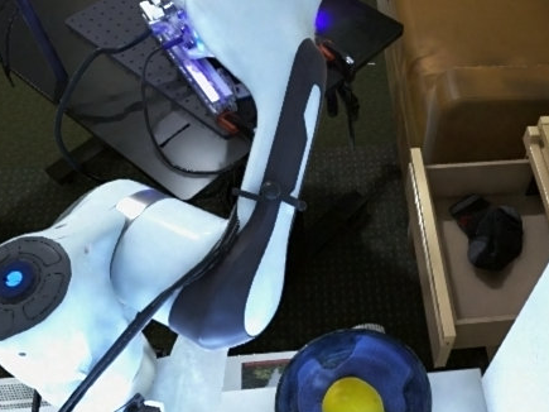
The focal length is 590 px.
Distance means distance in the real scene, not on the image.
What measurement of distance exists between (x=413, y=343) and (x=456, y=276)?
55.0cm

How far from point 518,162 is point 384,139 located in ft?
3.085

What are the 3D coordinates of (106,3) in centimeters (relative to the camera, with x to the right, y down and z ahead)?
(-32.4, -40.4, 128.8)

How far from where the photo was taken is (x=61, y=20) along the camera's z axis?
1283 mm

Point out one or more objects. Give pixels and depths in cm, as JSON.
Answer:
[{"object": "lemon", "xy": [343, 411], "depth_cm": 66.4}]

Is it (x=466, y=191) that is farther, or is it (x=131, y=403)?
(x=466, y=191)

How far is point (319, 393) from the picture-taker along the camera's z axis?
73.4 centimetres

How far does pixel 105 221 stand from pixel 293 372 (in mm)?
348

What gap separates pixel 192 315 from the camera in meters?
0.445

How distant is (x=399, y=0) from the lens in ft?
5.698

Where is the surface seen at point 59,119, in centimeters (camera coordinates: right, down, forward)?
(-36.6, -14.9, 113.2)

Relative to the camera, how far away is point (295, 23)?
48.3 cm

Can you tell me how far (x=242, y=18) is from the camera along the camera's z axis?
0.477m

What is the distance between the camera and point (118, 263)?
473 millimetres

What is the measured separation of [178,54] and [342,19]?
0.348 metres

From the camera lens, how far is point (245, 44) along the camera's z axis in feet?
1.563
